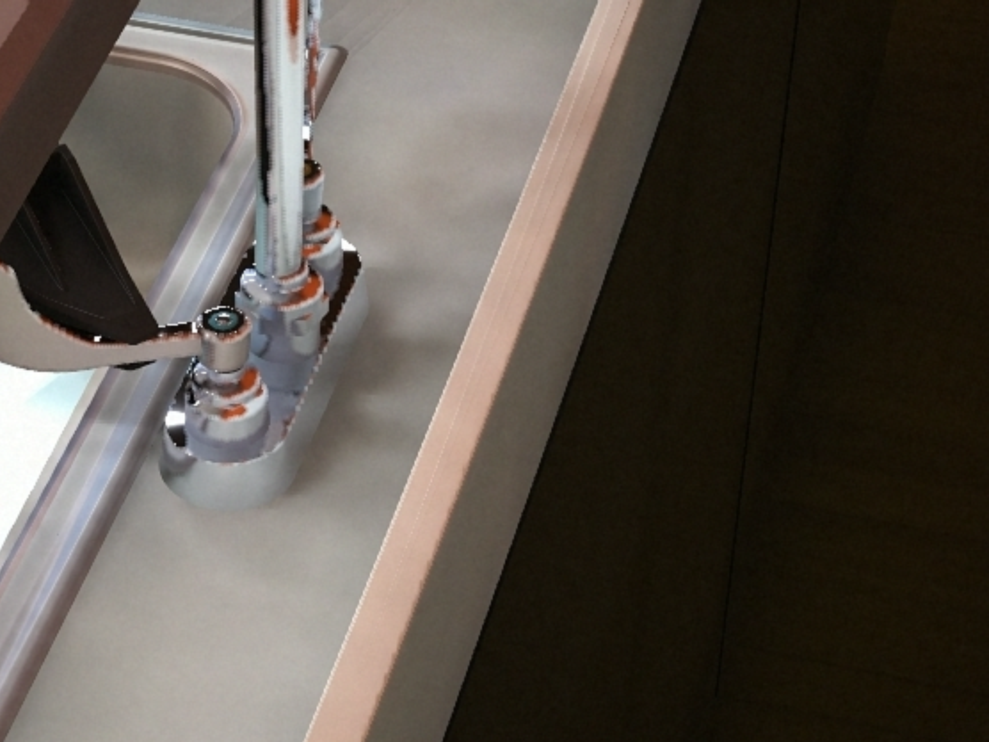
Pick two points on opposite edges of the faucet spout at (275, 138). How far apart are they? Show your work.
Real span: about 1.7 cm
Opposite edges: (256, 138), (304, 138)
Apparent span = 304 - 256 = 48 px
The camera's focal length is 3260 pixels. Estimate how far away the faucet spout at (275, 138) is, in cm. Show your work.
Distance = focal length * real span / apparent span = 3260 * 1.7 / 48 = 115.5 cm
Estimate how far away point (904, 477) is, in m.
2.571
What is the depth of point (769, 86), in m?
1.891
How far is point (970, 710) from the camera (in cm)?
236.8
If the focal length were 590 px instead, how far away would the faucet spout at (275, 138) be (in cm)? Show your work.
Distance = focal length * real span / apparent span = 590 * 1.7 / 48 = 20.9 cm
